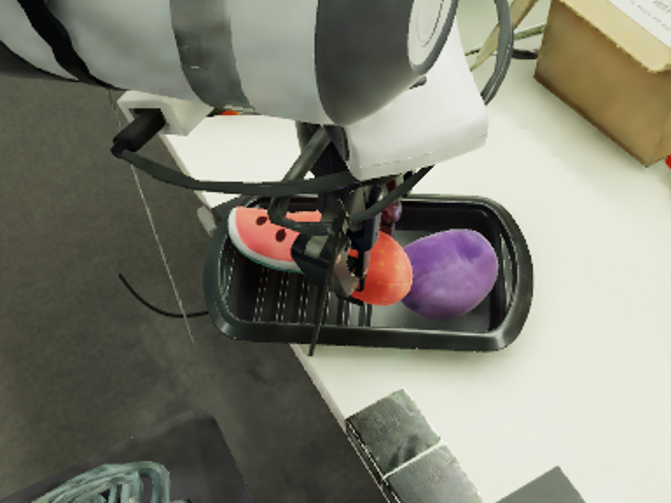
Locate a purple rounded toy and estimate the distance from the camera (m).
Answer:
[456, 285], 0.528 m

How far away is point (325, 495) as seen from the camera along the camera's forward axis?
4.185 ft

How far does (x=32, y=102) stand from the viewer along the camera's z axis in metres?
1.971

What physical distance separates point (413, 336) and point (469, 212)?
0.453 feet

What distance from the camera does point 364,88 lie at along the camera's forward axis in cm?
22.6

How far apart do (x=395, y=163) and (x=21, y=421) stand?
50.54 inches

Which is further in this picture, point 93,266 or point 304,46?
point 93,266

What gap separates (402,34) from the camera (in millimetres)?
219

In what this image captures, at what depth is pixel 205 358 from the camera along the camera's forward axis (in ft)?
4.779

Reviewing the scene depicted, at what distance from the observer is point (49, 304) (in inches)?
61.14

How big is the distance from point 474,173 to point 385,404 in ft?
0.821

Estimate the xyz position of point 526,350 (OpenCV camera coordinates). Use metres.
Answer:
(0.146, 0.075, 0.558)

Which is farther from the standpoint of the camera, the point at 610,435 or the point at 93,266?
the point at 93,266

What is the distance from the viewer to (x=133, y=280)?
1.585 metres

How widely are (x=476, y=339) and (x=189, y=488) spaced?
23.7 cm

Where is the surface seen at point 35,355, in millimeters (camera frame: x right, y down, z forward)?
(-593, 206, 1476)

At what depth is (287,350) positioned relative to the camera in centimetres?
146.2

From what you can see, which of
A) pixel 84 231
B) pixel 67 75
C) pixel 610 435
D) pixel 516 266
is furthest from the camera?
pixel 84 231
